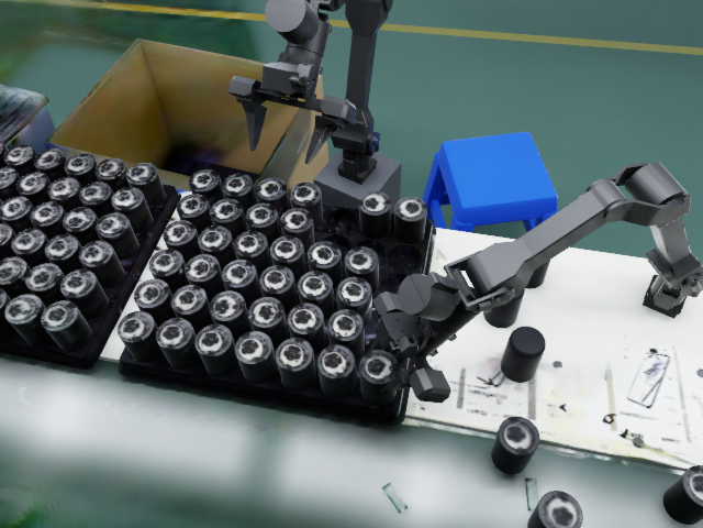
Query: camera to the black cylinder at column 103, row 255 distance pls
Options: 118.8 centimetres | 42.1 centimetres | 199.7 centimetres | 70.7 centimetres
Result: 118.8 centimetres
Query: Estimate the camera's range to the spot at column 236, row 175.
Options: 21.5 centimetres | 39.1 centimetres | 71.2 centimetres | 129.5 centimetres
Result: 129.5 centimetres
Query: Distance of the spot at column 109, row 138 relative to the black cylinder at column 103, row 255?
Options: 54.9 centimetres | 99.3 centimetres
Result: 99.3 centimetres
Query: how far away is the spot at column 342, row 422 from the camera in this shot
Options: 447.4 centimetres | 221.5 centimetres | 109.7 centimetres
Result: 109.7 centimetres
